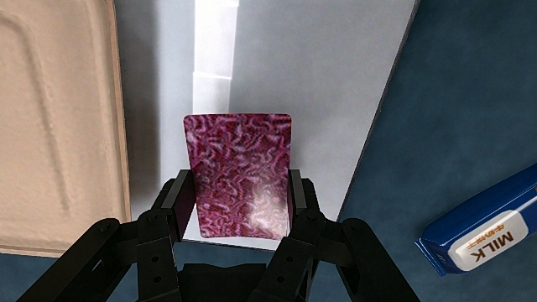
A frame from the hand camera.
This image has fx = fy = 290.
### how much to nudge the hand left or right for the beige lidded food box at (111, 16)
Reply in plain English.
The left/right gap between the gripper fingers and the beige lidded food box at (111, 16) measures 0.056 meters to the left.

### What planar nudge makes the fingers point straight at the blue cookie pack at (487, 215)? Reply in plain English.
Lining the jaws up with the blue cookie pack at (487, 215) requires a translation of 0.184 meters to the right and 0.050 meters down.

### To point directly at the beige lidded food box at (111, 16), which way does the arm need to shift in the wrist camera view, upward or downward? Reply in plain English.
The gripper, to aim squarely at the beige lidded food box at (111, 16), must move in the image up.

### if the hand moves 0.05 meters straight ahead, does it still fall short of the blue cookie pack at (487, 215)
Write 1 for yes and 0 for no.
0

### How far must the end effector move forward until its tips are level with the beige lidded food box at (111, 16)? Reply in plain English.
The fingertips would draw level with the beige lidded food box at (111, 16) after a forward move of 0.007 meters.

